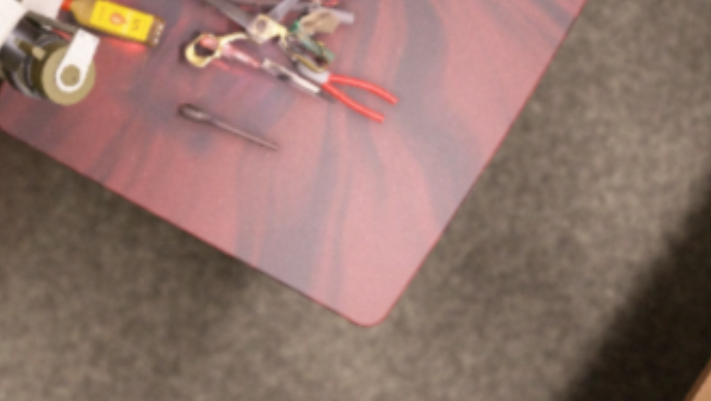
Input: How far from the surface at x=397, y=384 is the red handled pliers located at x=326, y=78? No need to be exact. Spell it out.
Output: Ninety-five centimetres.
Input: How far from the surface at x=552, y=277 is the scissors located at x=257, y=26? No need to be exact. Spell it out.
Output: One hundred ten centimetres.
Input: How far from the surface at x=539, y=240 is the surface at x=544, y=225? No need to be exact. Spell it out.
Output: Three centimetres.
